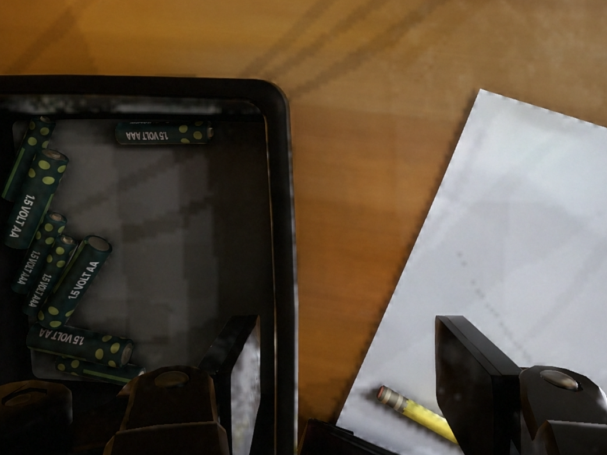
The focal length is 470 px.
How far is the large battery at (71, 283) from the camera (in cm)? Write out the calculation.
Physical size ≈ 5.1 cm
Endpoints: (44, 327), (102, 237)
Apparent size = √((102 − 44)² + (327 − 237)²) = 107 px
Distance = focal length × physical size / apparent size = 470 × 5.1 / 107 = 22.4 cm
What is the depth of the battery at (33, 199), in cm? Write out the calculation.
Physical size ≈ 5.2 cm
Endpoints: (13, 247), (55, 150)
Apparent size = √((55 − 13)² + (247 − 150)²) = 106 px
Distance = focal length × physical size / apparent size = 470 × 5.2 / 106 = 23.1 cm
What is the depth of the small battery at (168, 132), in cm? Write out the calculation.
Physical size ≈ 4.5 cm
Endpoints: (115, 133), (213, 132)
Apparent size = √((213 − 115)² + (133 − 132)²) = 98 px
Distance = focal length × physical size / apparent size = 470 × 4.5 / 98 = 21.6 cm
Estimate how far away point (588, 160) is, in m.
0.195
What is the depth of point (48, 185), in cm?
22.3
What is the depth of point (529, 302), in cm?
21.9
